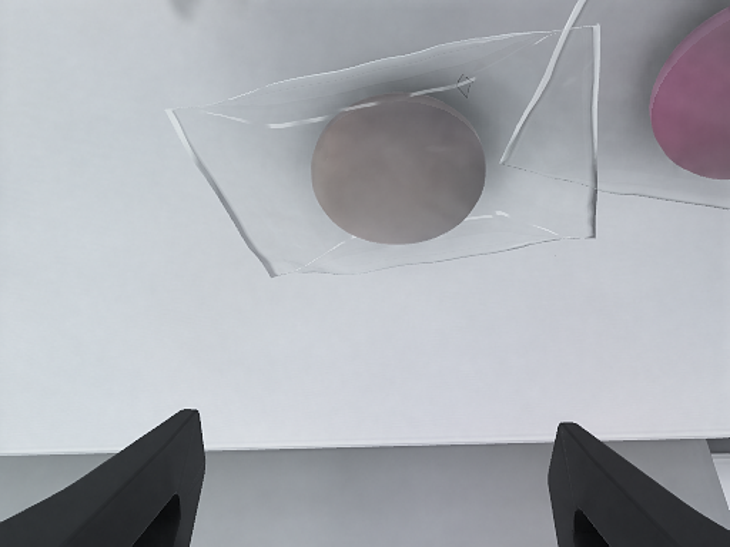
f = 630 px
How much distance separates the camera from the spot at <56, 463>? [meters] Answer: approximately 0.314 metres
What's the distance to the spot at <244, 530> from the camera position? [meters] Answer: approximately 0.285 metres
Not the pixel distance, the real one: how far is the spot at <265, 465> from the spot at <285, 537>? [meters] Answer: approximately 0.036 metres
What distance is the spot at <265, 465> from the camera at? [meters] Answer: approximately 0.302 metres
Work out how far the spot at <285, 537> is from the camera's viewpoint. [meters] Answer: approximately 0.281 metres
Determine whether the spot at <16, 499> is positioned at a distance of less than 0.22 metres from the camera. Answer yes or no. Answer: no
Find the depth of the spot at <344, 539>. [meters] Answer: approximately 0.278 metres
